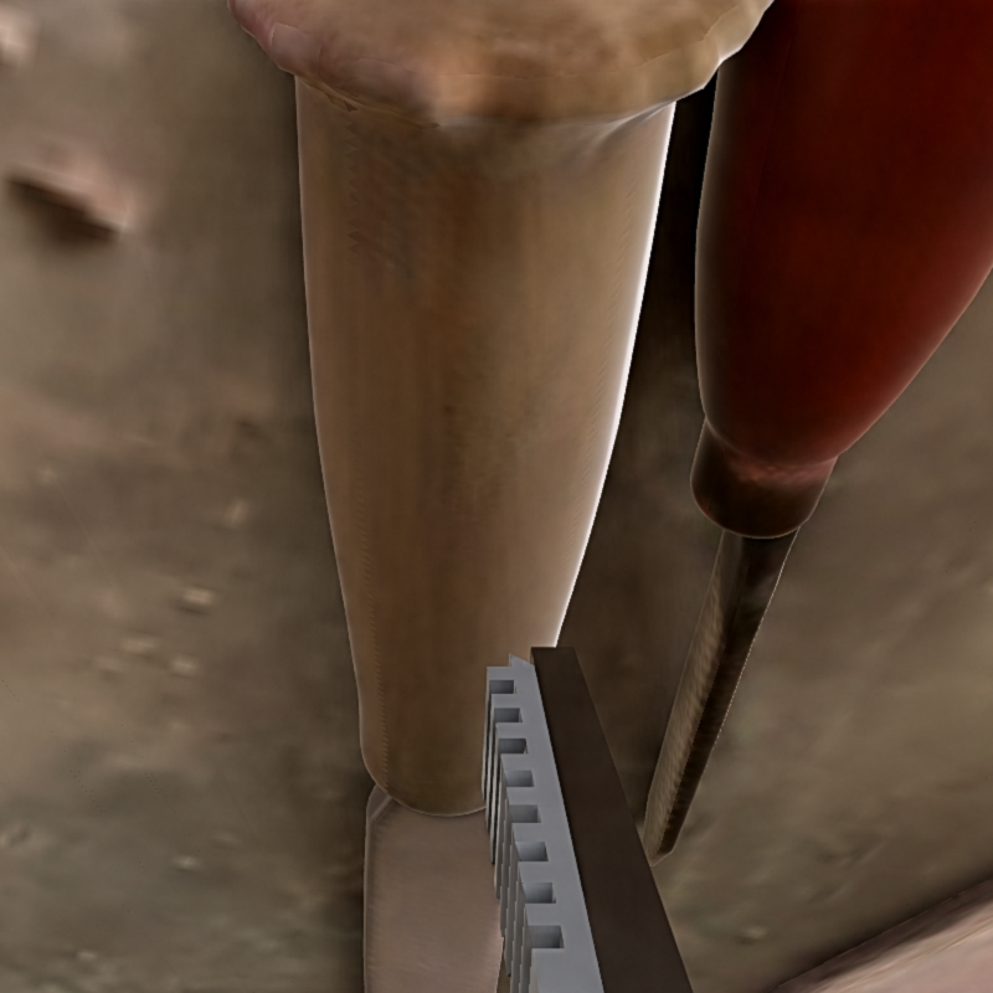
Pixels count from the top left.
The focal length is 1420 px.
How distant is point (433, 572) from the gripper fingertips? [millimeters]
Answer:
31
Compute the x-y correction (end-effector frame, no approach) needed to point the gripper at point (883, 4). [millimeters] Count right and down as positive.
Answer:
48, -56
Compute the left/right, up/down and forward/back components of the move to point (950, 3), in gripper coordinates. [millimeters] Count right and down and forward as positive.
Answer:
52, -56, 7
